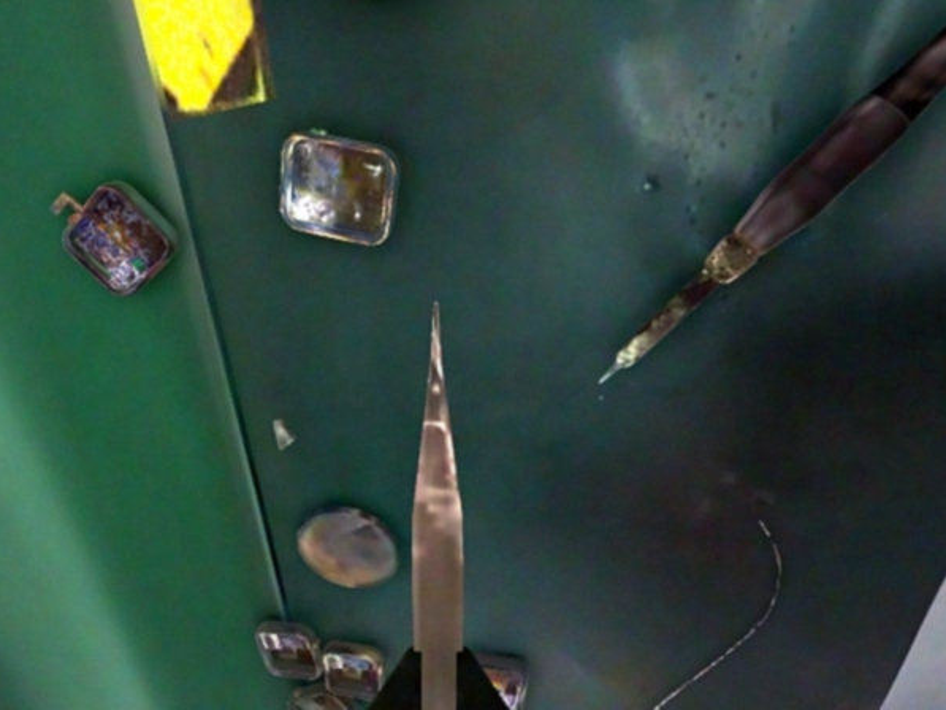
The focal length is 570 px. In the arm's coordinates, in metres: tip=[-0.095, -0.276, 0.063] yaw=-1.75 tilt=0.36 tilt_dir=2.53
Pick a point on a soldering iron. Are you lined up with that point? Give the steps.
Soldering iron: pixel (859, 151)
Spot straight below the gripper: (487, 373)
Offset right in the picture ≈ 0.109 m
Offset up in the picture ≈ 0.099 m
Picture right, in the arm's axes = (cos(yaw), sin(yaw)) = (cos(-1.75), sin(-1.75)) = (-0.178, -0.984)
Picture up, in the arm's axes = (-sin(yaw), cos(yaw)) = (0.984, -0.178)
Move = offset right * picture right + offset up * picture up = 0.109 * (-0.178, -0.984) + 0.099 * (0.984, -0.178) = (0.078, -0.125) m
New position = tip + move = (-0.095, -0.276) + (0.078, -0.125) = (-0.017, -0.401) m
Distance to move = sqrt(0.078^2 + (-0.125)^2) = 0.147 m
Lined up (within 0.02 m)? 0.147 >= 0.02, so no
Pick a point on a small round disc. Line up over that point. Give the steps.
Small round disc: pixel (362, 557)
Spot straight below the gripper: (487, 373)
Offset right in the picture ≈ -0.062 m
Offset up in the picture ≈ -0.118 m
Picture right, in the arm's axes = (cos(yaw), sin(yaw)) = (cos(-1.75), sin(-1.75)) = (-0.178, -0.984)
Picture up, in the arm's axes = (-sin(yaw), cos(yaw)) = (0.984, -0.178)
Move = offset right * picture right + offset up * picture up = -0.062 * (-0.178, -0.984) + (-0.118) * (0.984, -0.178) = (-0.105, 0.082) m
New position = tip + move = (-0.095, -0.276) + (-0.105, 0.082) = (-0.200, -0.194) m
Distance to move = sqrt((-0.105)^2 + 0.082^2) = 0.133 m
Lined up before moving (within 0.02 m)? 0.133 >= 0.02, so no
